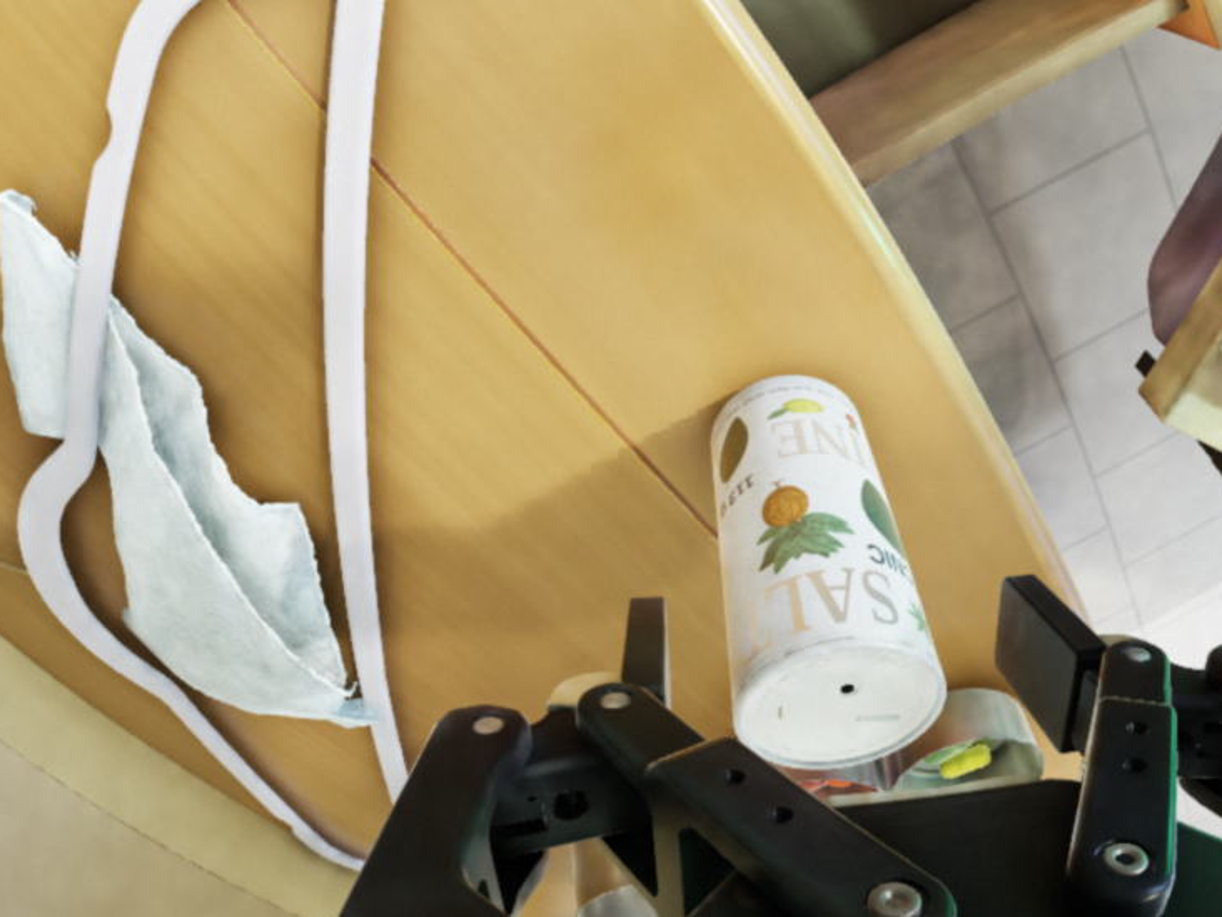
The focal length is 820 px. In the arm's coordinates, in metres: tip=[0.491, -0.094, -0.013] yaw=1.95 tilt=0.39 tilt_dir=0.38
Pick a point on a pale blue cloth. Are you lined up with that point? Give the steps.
Pale blue cloth: at (211, 598)
Where the gripper would land: (793, 438)
Gap right in the picture ≈ -0.178 m
Gap up in the picture ≈ -0.033 m
Picture right, in the arm's axes = (cos(yaw), sin(yaw)) = (cos(1.95), sin(1.95)) = (-0.370, 0.929)
Picture up, in the arm's axes = (-sin(yaw), cos(yaw)) = (-0.929, -0.370)
Move = gap right × picture right + gap up × picture up = -0.178 × (-0.370, 0.929) + (-0.033) × (-0.929, -0.370) = (0.097, -0.153) m
Target = tip + move = (0.491, -0.094) + (0.097, -0.153) = (0.588, -0.247) m
Distance to move = √(0.097² + (-0.153)²) = 0.181 m
Lined up (within 0.02 m)? 0.181 ≥ 0.02, so no
